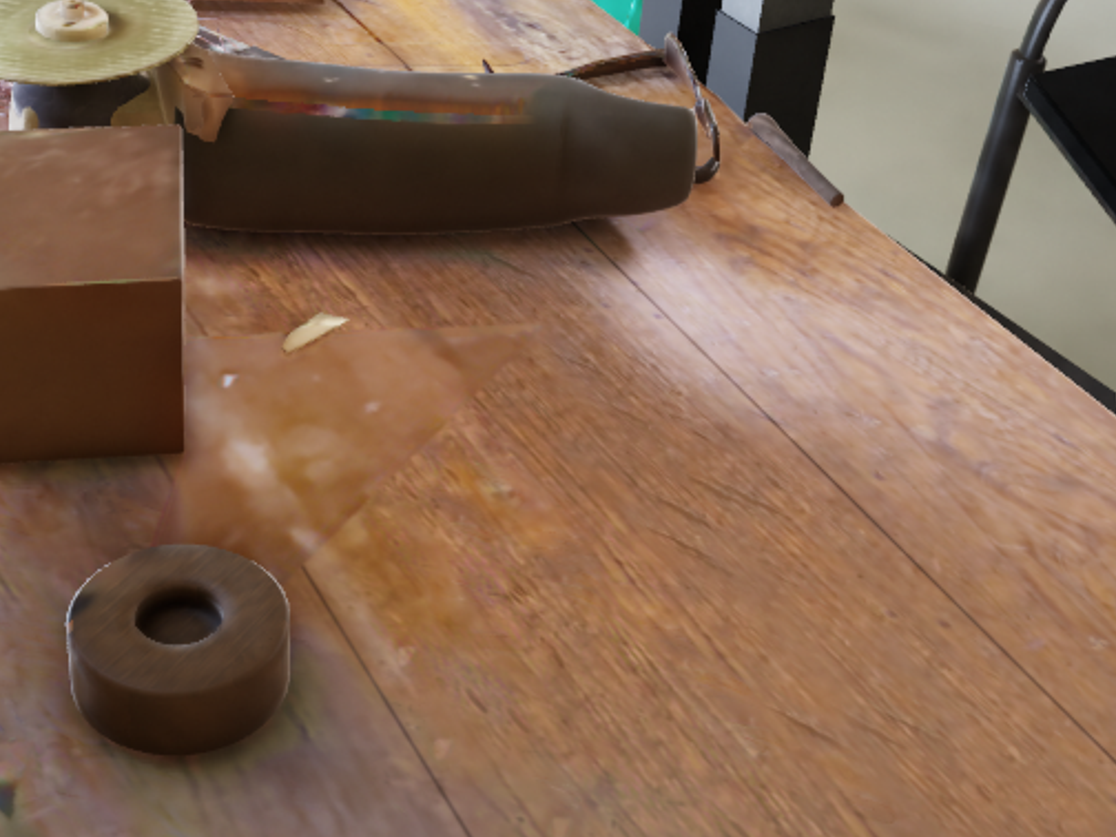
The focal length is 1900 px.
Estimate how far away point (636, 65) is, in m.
0.970
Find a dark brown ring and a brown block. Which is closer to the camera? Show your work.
Dark brown ring: at (156, 643), depth ≈ 58.3 cm
Brown block: at (40, 297), depth ≈ 65.6 cm
Comparison: 58.3 < 65.6
Answer: dark brown ring
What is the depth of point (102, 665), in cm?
57.5
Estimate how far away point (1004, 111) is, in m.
1.866
